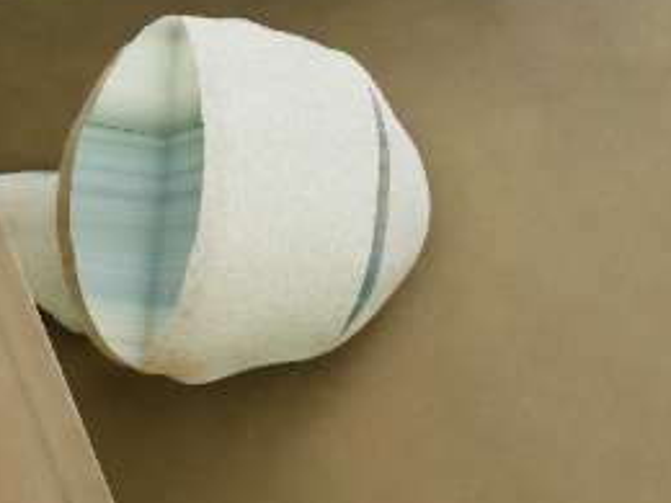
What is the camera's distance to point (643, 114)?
55.5cm

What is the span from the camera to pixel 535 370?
1.595 ft

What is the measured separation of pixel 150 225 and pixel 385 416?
0.116m

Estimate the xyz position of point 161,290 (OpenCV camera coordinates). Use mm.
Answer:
(-54, 12, 405)

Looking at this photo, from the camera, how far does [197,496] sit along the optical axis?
0.454 metres

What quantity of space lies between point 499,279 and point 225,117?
0.151m

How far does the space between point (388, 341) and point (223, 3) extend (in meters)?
0.173

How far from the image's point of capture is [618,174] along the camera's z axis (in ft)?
1.762

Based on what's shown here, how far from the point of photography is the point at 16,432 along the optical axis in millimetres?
194

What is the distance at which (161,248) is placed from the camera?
0.410 meters

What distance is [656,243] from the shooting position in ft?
1.717

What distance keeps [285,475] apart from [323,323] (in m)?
0.063

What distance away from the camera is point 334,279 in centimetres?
42.3

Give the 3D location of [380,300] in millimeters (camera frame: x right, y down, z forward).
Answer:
(16, 17, 453)

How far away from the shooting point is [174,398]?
0.469 metres

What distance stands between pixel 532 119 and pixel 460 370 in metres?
0.122

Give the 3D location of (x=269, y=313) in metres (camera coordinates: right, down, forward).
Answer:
(-0.021, 0.020, 0.412)
